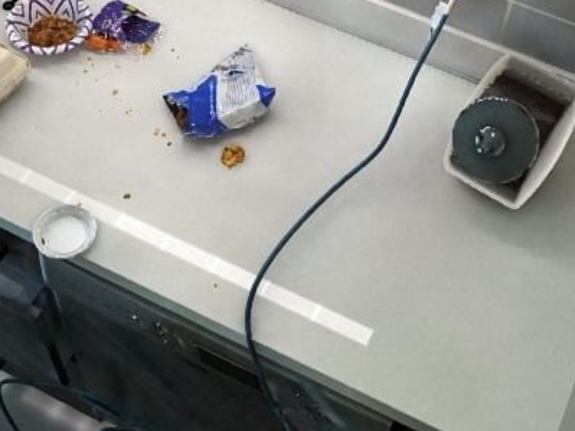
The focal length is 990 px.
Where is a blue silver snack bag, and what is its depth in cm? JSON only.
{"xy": [237, 100], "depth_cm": 160.2}
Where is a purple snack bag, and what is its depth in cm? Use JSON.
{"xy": [136, 38], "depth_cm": 170.6}
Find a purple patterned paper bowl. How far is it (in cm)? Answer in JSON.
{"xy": [36, 3], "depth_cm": 173.7}
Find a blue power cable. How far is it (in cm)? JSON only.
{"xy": [438, 22], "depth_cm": 151.5}
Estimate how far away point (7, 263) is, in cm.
168.2
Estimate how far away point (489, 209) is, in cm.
156.3
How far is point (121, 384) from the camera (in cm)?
184.8
